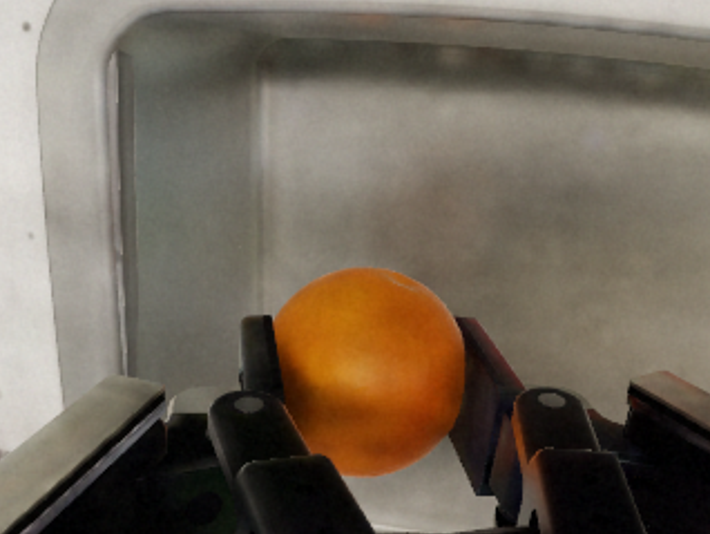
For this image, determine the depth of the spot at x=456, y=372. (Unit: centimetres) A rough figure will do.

15 centimetres

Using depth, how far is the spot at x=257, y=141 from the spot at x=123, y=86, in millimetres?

66 millimetres

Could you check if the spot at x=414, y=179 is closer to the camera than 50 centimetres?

yes

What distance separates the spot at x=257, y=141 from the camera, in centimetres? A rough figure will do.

21 centimetres

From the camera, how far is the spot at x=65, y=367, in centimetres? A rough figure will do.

16 centimetres

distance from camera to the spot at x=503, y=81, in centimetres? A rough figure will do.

19 centimetres

